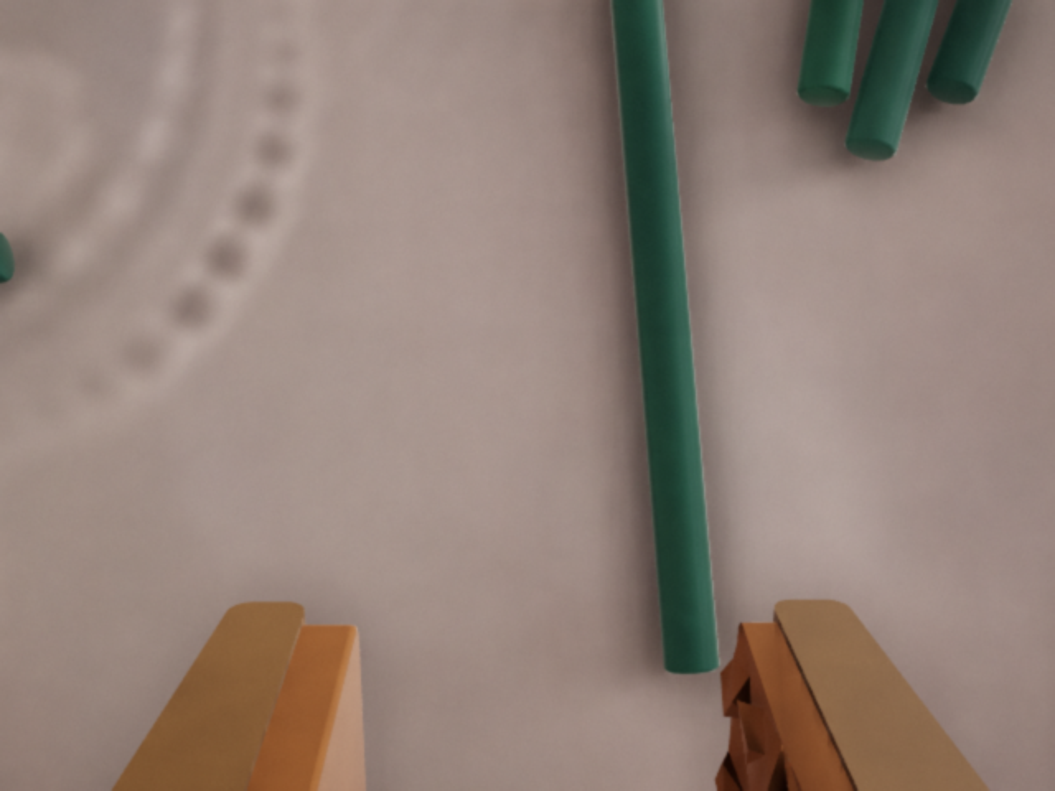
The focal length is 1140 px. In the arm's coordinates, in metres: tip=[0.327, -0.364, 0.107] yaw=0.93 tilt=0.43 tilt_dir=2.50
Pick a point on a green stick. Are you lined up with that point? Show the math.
Green stick: at (670, 307)
Going straight down, the gripper lands at: (526, 645)
Error right in the picture ≈ 0.014 m
Error up in the picture ≈ 0.030 m
Picture right, in the arm's axes = (cos(yaw), sin(yaw)) = (cos(0.93), sin(0.93)) = (0.598, 0.802)
Picture up, in the arm's axes = (-sin(yaw), cos(yaw)) = (-0.802, 0.598)
Move = error right * picture right + error up * picture up = 0.014 * (0.598, 0.802) + 0.030 * (-0.802, 0.598) = (-0.016, 0.029) m
Target = tip + move = (0.327, -0.364) + (-0.016, 0.029) = (0.311, -0.335) m
Distance to move = sqrt((-0.016)^2 + 0.029^2) = 0.033 m
Lined up (within 0.02 m)? 0.033 >= 0.02, so no
